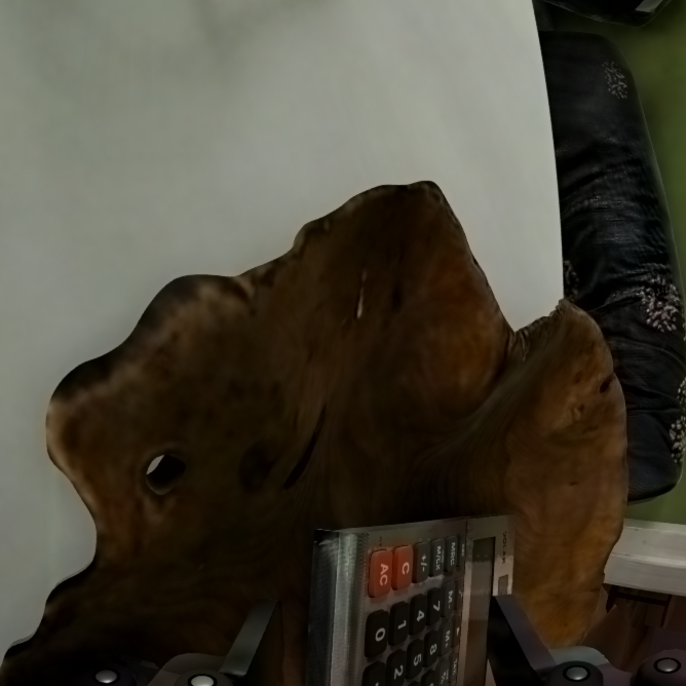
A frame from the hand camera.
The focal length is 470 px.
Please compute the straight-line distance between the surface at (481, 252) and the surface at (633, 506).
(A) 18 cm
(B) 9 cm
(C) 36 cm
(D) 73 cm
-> D
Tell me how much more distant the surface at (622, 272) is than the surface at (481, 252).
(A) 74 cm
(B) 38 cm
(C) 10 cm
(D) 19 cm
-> B
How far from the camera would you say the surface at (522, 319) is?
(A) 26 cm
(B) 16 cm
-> A
